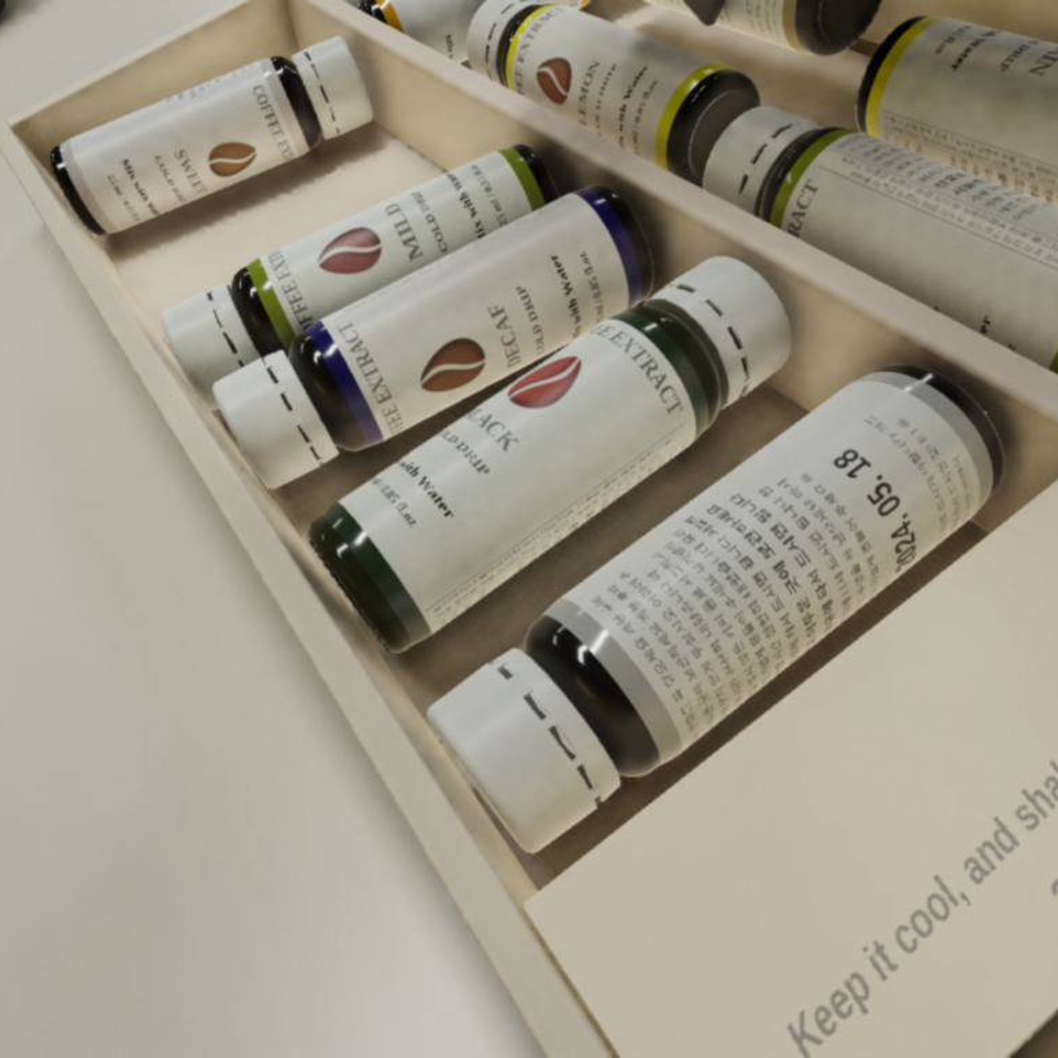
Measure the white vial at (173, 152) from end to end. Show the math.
Actual size ≈ 6.4 cm
Edge pixels: (66, 197), (308, 96)
Size in the image = √((308 - 66)² + (197 - 96)²) = 262 px
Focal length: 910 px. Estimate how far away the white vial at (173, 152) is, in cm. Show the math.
Depth = focal length · actual size / size in the image = 910 · 6.4 / 262 = 22.2 cm
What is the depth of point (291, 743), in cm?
13.6
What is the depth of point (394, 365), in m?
0.149
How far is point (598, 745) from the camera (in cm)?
10.2
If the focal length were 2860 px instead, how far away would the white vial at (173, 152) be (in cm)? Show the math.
Depth = focal length · actual size / size in the image = 2860 · 6.4 / 262 = 69.9 cm
